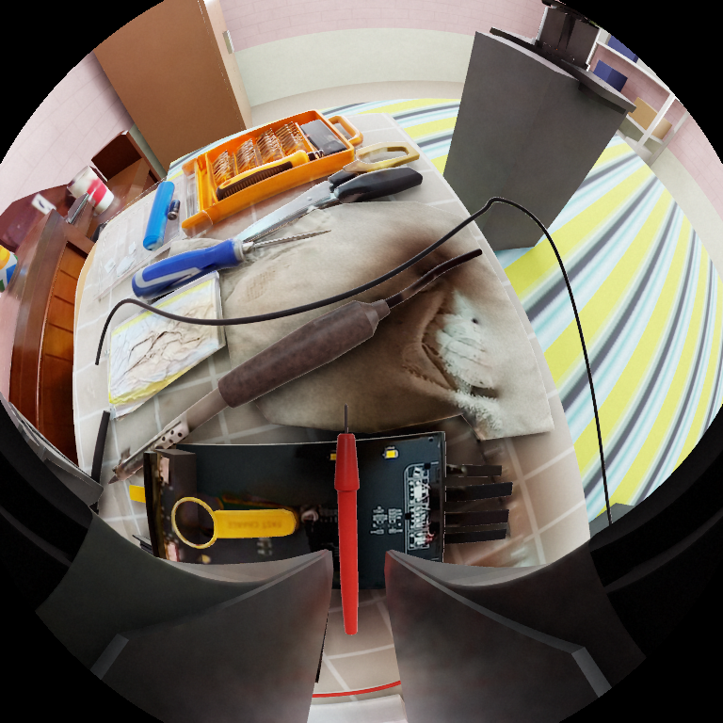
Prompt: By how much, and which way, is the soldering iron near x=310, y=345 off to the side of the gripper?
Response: My estimate is 22 mm left.

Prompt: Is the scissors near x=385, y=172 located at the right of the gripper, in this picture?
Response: Yes

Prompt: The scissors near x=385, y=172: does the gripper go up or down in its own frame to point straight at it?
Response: Go up.

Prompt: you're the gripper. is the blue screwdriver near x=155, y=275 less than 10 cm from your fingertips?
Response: No

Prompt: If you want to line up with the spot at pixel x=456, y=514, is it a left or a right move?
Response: I'm going with right.

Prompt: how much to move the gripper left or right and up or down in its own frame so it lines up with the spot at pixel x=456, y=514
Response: To line the gripper up with the spot at pixel x=456, y=514 in its own frame, it should move 48 mm right and 14 mm down.

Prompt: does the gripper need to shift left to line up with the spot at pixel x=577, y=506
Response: No

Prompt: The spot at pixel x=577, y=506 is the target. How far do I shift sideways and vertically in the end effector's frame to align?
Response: It's 131 mm right and 25 mm down in the gripper's frame.

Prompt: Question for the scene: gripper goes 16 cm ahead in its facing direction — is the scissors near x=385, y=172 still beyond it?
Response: No

